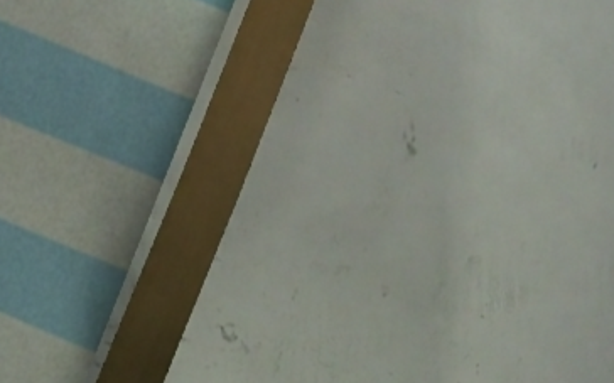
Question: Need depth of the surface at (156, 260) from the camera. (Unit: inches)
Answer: Roughly 6.0 inches.

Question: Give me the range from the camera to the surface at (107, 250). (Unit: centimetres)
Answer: The surface at (107, 250) sits about 17.8 centimetres away.

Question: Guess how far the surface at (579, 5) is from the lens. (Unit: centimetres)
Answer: Maybe 30.0 centimetres.

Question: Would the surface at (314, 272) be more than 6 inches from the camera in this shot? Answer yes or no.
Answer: yes

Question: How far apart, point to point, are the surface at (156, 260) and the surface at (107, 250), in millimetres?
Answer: About 30 millimetres.

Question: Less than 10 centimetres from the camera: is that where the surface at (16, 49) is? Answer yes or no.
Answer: no

